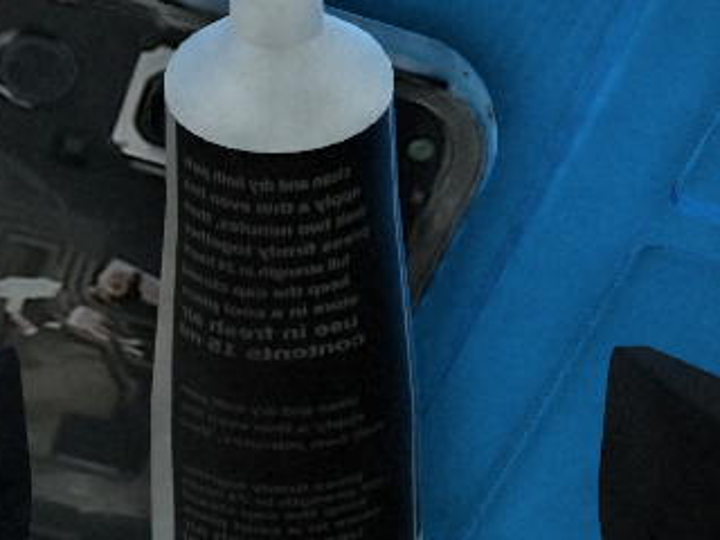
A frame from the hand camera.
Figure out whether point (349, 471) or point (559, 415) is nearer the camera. point (349, 471)
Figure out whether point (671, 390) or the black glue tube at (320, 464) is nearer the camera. point (671, 390)
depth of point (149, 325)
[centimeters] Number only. 14.4
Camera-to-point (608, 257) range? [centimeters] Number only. 14.8
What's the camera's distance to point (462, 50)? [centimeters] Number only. 13.4
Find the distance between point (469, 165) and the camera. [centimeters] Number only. 13.3
